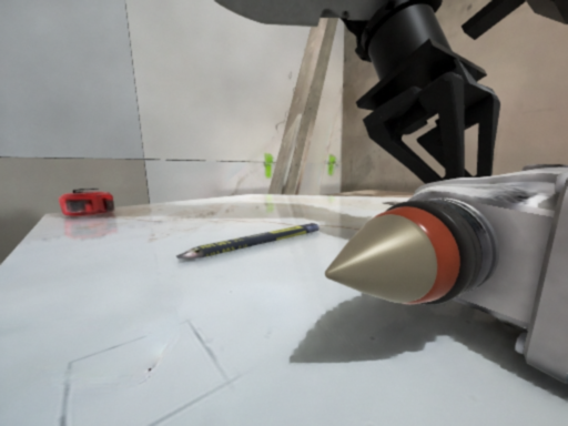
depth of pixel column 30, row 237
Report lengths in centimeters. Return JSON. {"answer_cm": 28.5}
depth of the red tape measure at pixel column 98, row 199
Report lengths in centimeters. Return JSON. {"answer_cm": 40.5}
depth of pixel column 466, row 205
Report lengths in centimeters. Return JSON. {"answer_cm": 9.8}
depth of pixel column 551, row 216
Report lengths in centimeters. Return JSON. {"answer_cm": 8.2}
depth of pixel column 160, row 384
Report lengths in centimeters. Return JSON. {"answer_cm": 8.9}
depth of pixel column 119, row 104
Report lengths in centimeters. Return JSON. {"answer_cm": 71.5}
